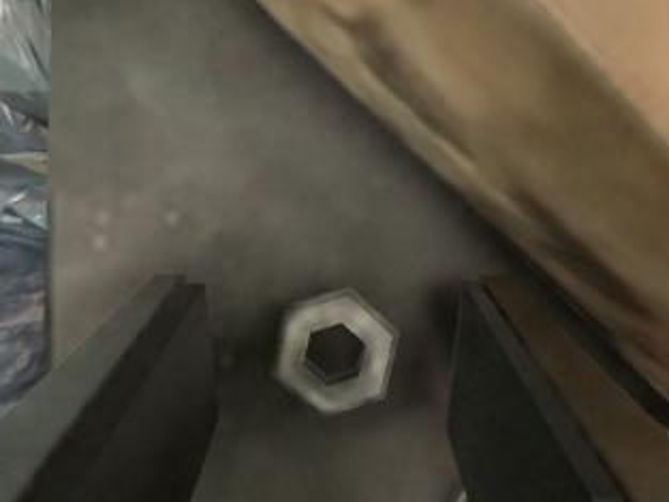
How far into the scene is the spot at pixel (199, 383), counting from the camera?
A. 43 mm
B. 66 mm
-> B
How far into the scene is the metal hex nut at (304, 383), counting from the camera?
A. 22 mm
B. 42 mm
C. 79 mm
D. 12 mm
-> C
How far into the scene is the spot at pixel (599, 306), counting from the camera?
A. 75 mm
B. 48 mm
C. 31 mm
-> A
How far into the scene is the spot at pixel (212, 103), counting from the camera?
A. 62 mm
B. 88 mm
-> B
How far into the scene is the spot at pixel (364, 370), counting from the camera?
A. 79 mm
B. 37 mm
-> A
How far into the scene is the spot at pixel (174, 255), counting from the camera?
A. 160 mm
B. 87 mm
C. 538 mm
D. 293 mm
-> B
